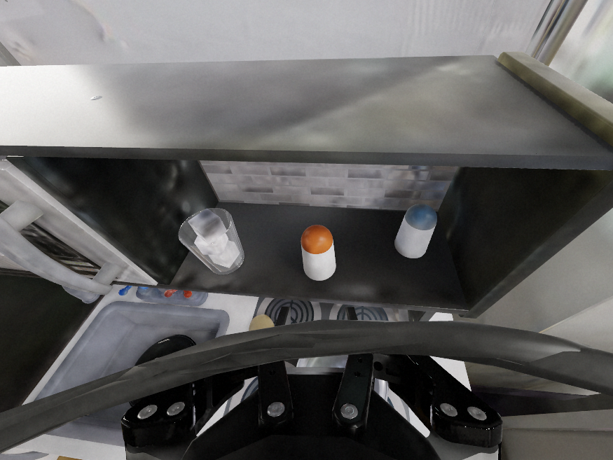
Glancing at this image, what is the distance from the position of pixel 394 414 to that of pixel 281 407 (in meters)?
0.042

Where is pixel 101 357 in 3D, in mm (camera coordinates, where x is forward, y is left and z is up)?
(477, 365, -234)

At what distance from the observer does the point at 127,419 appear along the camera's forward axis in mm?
92

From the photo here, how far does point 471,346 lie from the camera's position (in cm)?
3.2

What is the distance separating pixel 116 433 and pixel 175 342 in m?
0.137

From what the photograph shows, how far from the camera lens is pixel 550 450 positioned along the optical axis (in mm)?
514

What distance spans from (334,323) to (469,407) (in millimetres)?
84

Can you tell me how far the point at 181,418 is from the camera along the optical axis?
0.091 meters

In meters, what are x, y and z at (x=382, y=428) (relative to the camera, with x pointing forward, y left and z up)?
(0.083, -0.028, -0.070)

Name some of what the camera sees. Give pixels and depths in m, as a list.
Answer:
- cube [209,225]: 0.215 m
- microwave door [40,241]: 0.220 m

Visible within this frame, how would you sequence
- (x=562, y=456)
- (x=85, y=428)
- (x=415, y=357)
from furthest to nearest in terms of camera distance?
(x=562, y=456)
(x=85, y=428)
(x=415, y=357)

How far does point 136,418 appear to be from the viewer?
9.3 centimetres

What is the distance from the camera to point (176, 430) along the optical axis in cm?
9.1

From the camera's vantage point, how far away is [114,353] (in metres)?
0.499

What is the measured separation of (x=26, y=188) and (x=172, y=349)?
409 millimetres

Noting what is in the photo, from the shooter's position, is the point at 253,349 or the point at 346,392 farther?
the point at 346,392

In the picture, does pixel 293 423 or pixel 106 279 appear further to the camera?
pixel 106 279

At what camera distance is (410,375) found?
0.129 metres
